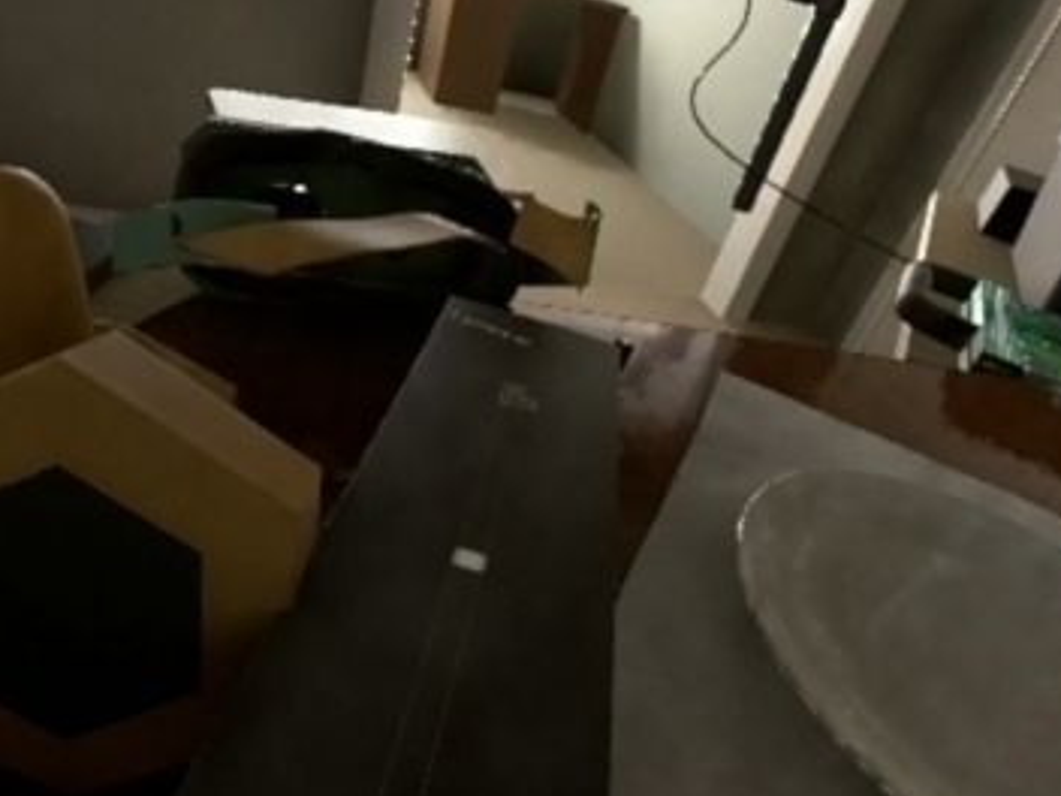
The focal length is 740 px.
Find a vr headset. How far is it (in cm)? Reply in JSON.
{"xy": [426, 239], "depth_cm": 29.9}
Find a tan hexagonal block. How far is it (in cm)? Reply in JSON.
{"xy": [43, 586], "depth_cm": 16.9}
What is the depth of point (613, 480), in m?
0.251
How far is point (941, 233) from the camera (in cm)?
125.6
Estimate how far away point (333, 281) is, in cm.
36.9
